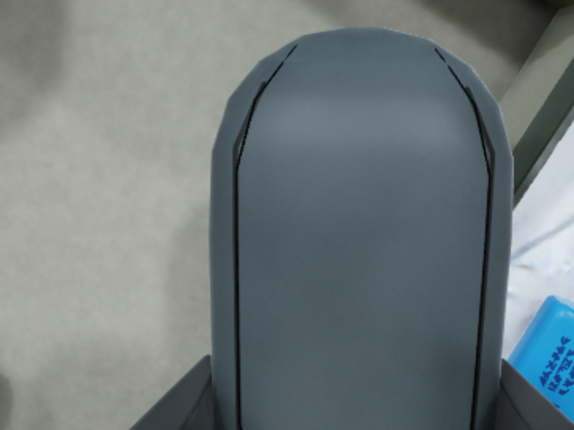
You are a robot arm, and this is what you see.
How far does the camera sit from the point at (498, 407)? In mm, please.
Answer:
95 millimetres
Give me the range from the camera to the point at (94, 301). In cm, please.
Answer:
19 centimetres
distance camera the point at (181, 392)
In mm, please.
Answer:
93 millimetres
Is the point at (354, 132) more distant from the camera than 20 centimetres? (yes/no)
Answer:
No
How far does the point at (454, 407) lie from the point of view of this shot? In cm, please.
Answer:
9 centimetres
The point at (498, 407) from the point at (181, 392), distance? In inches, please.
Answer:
2 inches
